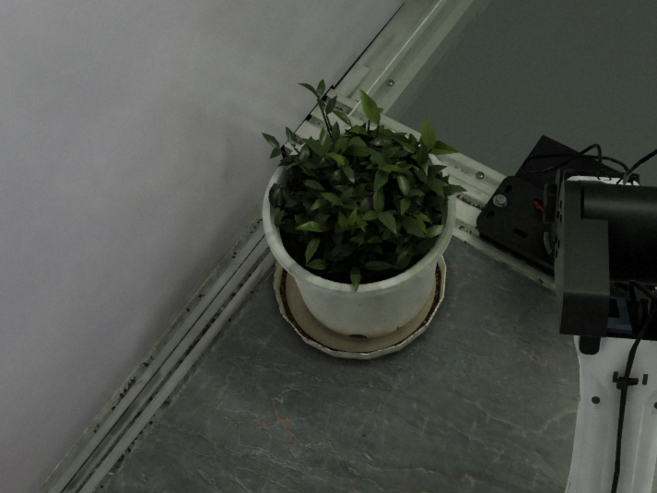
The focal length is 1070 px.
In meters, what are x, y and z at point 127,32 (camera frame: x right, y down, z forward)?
(-0.150, -0.160, 0.811)

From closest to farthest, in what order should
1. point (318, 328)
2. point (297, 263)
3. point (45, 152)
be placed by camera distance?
point (45, 152) < point (297, 263) < point (318, 328)

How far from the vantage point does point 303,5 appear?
103.7cm

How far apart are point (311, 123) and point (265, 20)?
7.55 inches

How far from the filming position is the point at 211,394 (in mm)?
1010

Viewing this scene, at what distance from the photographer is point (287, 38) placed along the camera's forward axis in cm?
104.1

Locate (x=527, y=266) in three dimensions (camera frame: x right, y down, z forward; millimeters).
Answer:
(197, 20, 1052)

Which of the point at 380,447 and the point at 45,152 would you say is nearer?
the point at 45,152

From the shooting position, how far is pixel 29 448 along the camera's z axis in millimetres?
970

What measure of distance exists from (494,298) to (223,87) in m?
0.327

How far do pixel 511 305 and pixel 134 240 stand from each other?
36.3 cm

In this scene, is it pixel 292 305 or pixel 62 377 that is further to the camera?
pixel 292 305

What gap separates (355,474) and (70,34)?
456mm

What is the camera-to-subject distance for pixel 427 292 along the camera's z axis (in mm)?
1002

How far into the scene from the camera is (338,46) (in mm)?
1148

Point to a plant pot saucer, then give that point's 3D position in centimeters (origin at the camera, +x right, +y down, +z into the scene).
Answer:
(308,322), at (-2.0, 7.3, 103.6)

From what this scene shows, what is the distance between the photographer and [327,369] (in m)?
1.013

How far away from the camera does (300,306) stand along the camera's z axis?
104.4 cm

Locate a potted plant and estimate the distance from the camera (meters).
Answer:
(352, 239), 0.875 meters
